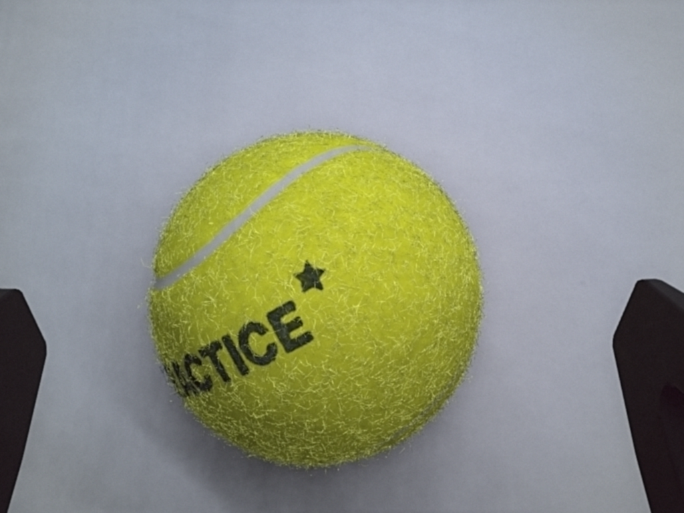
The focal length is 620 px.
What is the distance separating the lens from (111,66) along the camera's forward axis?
0.602ft

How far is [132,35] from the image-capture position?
187 millimetres

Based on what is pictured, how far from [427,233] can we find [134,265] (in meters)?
0.09

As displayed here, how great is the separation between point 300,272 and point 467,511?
8.3 cm

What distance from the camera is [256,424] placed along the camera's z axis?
102 millimetres

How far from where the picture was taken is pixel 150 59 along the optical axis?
7.26 inches

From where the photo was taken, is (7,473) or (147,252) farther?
(147,252)

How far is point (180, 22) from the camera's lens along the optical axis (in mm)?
189

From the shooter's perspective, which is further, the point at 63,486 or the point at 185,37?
the point at 185,37

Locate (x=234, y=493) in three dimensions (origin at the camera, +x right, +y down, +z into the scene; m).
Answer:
(-0.025, 0.056, 0.145)

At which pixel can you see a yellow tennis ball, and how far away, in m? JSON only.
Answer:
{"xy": [256, 322], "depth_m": 0.095}

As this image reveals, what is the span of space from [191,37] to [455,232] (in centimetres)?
11.8

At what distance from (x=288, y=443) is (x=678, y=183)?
5.29 inches

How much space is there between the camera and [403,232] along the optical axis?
10.1 centimetres

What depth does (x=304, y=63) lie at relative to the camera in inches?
7.27

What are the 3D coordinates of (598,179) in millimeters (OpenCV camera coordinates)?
(72, -22, 173)

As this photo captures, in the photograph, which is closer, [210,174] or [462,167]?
[210,174]

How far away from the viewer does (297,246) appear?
3.77 inches
